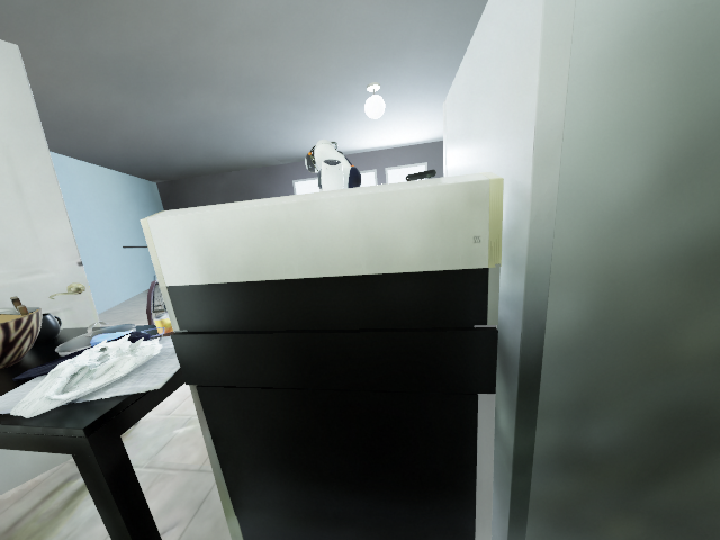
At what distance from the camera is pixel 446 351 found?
0.484 m

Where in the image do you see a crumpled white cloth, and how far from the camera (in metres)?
(101, 360), 0.684 metres

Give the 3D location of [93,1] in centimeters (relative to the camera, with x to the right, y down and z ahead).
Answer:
(-149.2, -150.5, 132.5)

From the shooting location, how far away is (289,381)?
56.5 centimetres

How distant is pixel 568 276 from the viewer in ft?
1.313

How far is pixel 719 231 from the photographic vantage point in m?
0.352

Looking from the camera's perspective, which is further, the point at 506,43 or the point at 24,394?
the point at 24,394

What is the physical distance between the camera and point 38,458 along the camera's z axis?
1.168m

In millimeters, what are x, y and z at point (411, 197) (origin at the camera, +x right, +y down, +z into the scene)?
(95, -134, 437)

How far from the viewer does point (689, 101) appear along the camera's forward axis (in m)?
0.322

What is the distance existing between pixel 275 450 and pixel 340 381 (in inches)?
11.54

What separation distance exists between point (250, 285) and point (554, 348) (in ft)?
2.041

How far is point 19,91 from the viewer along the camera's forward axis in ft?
3.570

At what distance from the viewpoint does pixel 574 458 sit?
48.4 centimetres

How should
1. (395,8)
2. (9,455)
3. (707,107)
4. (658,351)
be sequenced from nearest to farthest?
(707,107) → (658,351) → (9,455) → (395,8)

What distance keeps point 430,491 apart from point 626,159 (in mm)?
770

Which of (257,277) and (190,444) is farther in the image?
(190,444)

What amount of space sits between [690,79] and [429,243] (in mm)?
395
